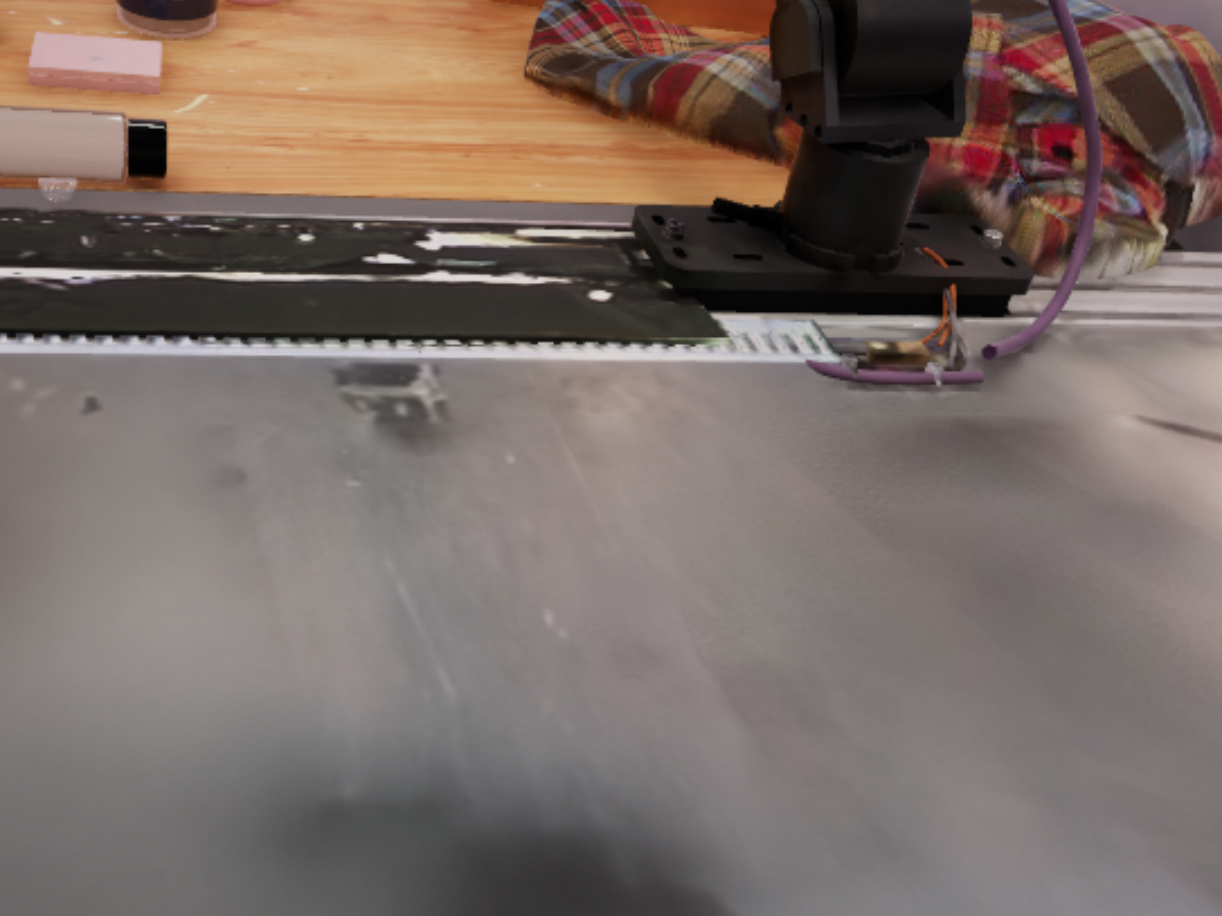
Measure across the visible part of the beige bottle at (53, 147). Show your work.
True size ≈ 4.6 cm
Edge pixels: (51, 200), (56, 108)
Size in pixels = sqrt((56 - 51)^2 + (200 - 108)^2) = 92 px
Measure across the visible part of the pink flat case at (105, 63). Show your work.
True size ≈ 7.2 cm
Edge pixels: (29, 58), (159, 68)
Size in pixels = sqrt((159 - 29)^2 + (68 - 58)^2) = 130 px
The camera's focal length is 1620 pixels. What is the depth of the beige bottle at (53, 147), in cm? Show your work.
Distance from the camera = focal length * true size / size in pixels = 1620 * 4.6 / 92 = 81.0 cm
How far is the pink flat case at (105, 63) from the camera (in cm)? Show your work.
Distance from the camera = focal length * true size / size in pixels = 1620 * 7.2 / 130 = 89.7 cm
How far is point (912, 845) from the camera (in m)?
0.517
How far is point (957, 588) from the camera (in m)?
0.632
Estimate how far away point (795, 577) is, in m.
0.625
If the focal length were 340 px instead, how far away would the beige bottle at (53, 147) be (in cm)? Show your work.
Distance from the camera = focal length * true size / size in pixels = 340 * 4.6 / 92 = 17.0 cm
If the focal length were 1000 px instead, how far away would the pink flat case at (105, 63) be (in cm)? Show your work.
Distance from the camera = focal length * true size / size in pixels = 1000 * 7.2 / 130 = 55.4 cm
